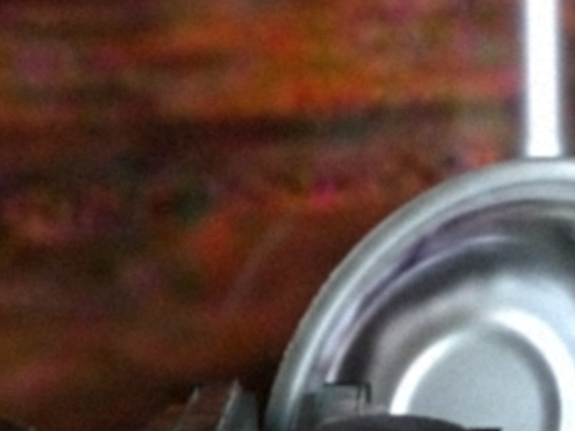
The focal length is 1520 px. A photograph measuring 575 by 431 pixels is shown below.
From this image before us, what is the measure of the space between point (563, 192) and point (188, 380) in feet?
0.16

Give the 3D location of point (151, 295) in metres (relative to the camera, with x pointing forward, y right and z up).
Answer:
(0.174, -0.015, -0.009)

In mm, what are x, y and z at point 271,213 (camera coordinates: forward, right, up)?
(179, -2, 0)

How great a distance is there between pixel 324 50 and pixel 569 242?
37 mm

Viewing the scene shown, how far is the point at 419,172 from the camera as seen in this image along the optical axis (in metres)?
0.19

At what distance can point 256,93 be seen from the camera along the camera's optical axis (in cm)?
17.6

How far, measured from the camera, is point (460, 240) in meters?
0.17

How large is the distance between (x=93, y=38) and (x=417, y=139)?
0.04m

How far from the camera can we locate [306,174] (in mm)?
180

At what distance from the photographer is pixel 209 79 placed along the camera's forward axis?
17.3cm

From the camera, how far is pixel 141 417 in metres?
0.17

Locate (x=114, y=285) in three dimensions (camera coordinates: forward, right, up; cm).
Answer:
(17.2, -1.9, -0.8)

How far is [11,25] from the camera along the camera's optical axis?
0.16 meters

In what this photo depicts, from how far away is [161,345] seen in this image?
0.575 ft

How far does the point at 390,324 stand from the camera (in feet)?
0.56
